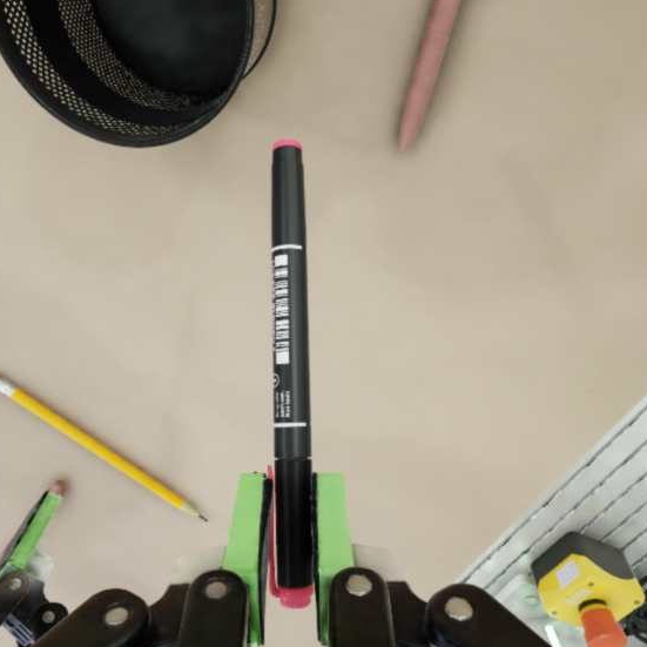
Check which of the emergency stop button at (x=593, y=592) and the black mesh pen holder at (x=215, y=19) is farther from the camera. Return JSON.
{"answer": "emergency stop button"}

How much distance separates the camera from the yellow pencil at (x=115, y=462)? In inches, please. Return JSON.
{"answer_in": 16}

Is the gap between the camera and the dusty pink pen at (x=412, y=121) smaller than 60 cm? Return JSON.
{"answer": true}

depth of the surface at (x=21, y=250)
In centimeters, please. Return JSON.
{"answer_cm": 32}

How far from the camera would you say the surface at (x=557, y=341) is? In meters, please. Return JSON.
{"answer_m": 0.35}

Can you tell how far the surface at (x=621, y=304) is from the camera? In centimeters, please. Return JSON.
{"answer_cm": 34}

